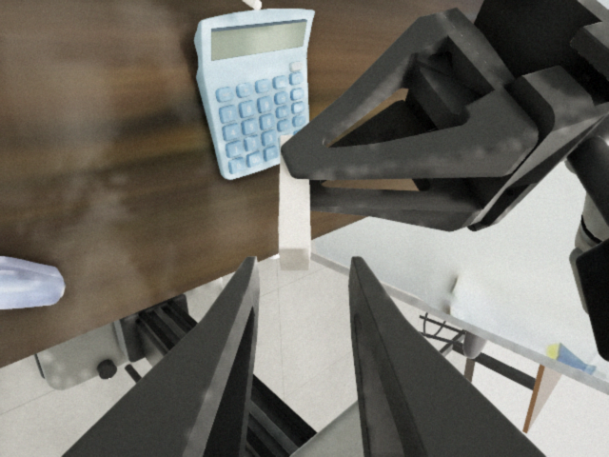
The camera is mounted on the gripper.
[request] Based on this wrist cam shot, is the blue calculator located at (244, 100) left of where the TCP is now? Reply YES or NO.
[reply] YES
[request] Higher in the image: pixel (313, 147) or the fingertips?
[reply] Pixel (313, 147) is higher in the image.
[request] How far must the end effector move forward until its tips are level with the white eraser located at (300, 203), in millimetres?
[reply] Around 21 mm to go.
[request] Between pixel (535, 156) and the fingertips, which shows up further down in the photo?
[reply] The fingertips are further down in the photo.
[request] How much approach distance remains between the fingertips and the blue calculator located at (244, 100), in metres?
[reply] Around 0.271 m forward.
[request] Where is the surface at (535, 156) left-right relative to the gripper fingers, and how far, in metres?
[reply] Just about 0.081 m right.
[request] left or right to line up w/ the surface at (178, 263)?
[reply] It's left for the surface at (178, 263).
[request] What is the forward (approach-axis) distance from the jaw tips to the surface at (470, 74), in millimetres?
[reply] 53 mm in the pointing direction.
